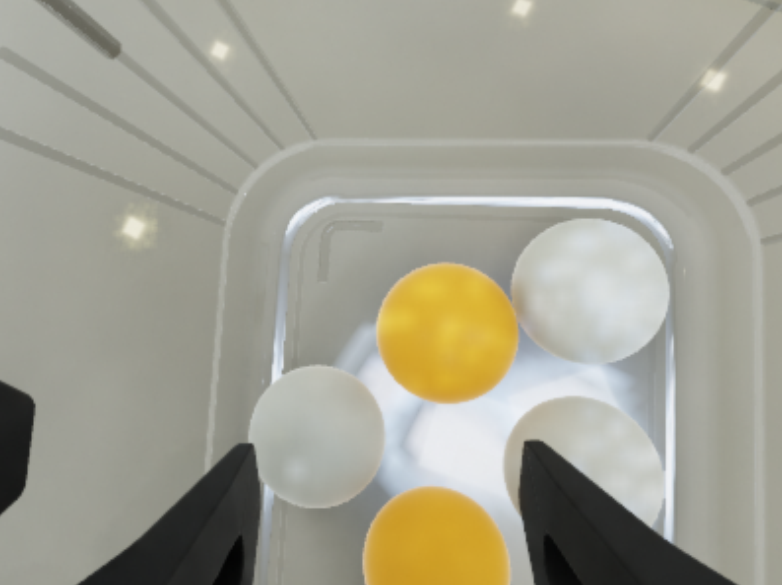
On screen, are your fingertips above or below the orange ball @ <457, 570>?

In the image, the fingertips are above the orange ball @ <457, 570>.

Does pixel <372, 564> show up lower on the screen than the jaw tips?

Yes.

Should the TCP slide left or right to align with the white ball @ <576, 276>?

To bring the tool in line with the white ball @ <576, 276>, nudge it right.

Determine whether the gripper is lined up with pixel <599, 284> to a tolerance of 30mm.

no

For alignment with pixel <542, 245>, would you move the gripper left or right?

In the photo, pixel <542, 245> is found to the right of the gripper.

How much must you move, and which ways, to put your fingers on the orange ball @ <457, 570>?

Relative to the gripper's fingertips, the orange ball @ <457, 570> is positioned 20mm to the right, 55mm down and 23mm forward.

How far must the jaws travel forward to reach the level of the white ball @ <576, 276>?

To be level with the white ball @ <576, 276>, the gripper must still advance 56mm.

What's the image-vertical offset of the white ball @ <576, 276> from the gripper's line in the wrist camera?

In the tool frame, the white ball @ <576, 276>'s up/down displacement from the approach line is 11mm up.

